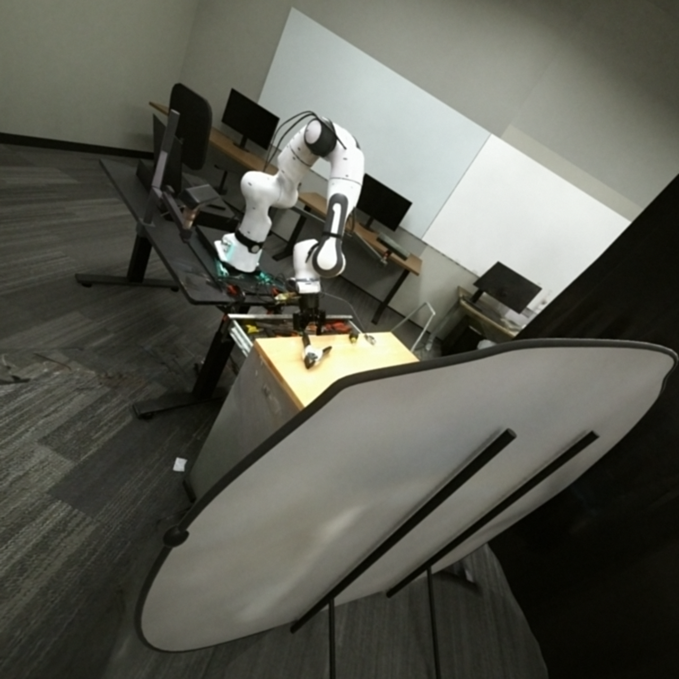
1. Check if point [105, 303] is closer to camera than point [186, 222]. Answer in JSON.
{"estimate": false}
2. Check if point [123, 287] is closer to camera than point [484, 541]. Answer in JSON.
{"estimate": false}
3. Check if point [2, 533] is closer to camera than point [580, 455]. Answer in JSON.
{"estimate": true}
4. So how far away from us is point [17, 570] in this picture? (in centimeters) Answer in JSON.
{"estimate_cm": 104}
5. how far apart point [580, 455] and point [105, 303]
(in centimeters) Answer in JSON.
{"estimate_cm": 247}
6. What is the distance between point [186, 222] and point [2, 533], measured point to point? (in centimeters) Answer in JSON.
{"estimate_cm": 112}
